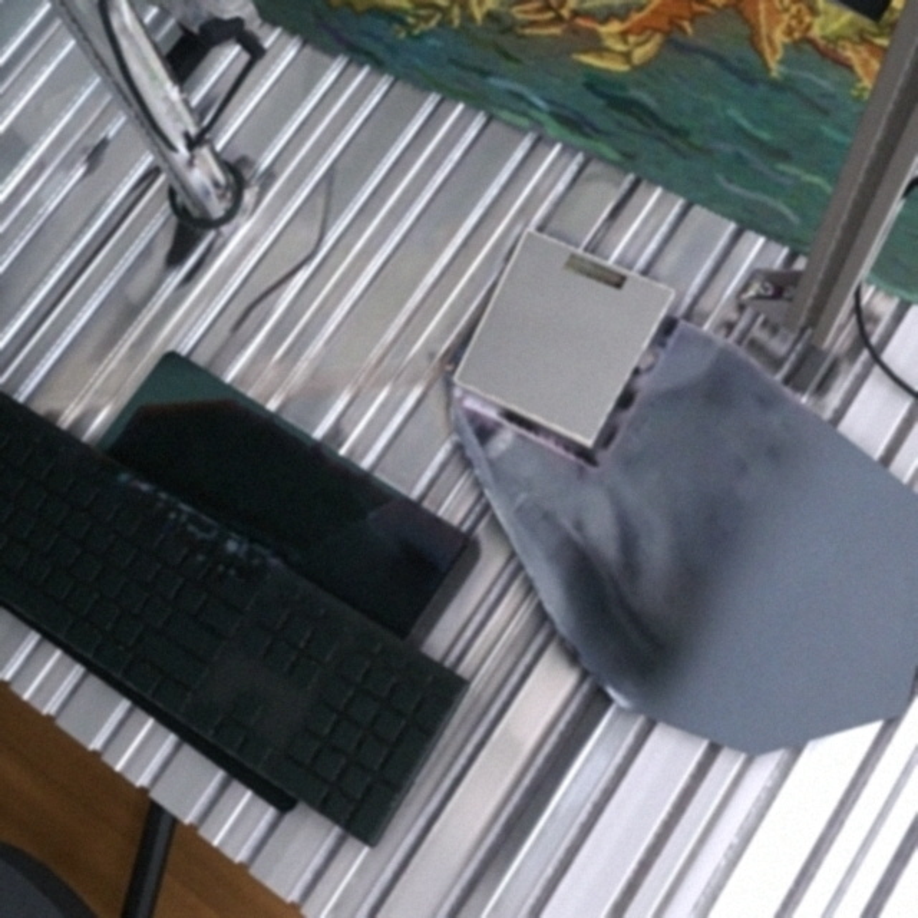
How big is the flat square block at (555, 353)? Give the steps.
True size ≈ 12.4 cm
Edges: (525, 417), (600, 259)
Size in the image = √((600 − 525)² + (417 − 259)²) = 175 px
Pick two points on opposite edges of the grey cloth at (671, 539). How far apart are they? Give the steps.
True size ≈ 22.2 cm
Edges: (576, 655), (793, 393)
Size in the image = √((793 − 576)² + (655 − 393)²) = 340 px
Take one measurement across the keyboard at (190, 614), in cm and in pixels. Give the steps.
True size ≈ 11.4 cm
Edges: (141, 694), (238, 538)
Size in the image = √((238 − 141)² + (694 − 538)²) = 184 px
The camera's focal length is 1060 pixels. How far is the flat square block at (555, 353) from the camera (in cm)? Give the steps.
Depth = focal length × true size / size in the image = 1060 × 12.4 / 175 = 75.1 cm
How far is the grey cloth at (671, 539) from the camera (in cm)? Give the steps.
Depth = focal length × true size / size in the image = 1060 × 22.2 / 340 = 69.2 cm
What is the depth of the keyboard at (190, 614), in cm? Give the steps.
Depth = focal length × true size / size in the image = 1060 × 11.4 / 184 = 65.7 cm
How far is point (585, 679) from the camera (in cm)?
66.6
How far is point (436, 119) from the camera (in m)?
0.787
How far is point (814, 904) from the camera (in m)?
0.619
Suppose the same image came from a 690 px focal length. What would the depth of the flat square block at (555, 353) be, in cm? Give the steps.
Depth = focal length × true size / size in the image = 690 × 12.4 / 175 = 48.9 cm
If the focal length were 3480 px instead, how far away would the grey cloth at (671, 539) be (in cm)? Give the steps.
Depth = focal length × true size / size in the image = 3480 × 22.2 / 340 = 227.2 cm
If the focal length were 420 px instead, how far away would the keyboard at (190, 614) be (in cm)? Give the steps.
Depth = focal length × true size / size in the image = 420 × 11.4 / 184 = 26.0 cm
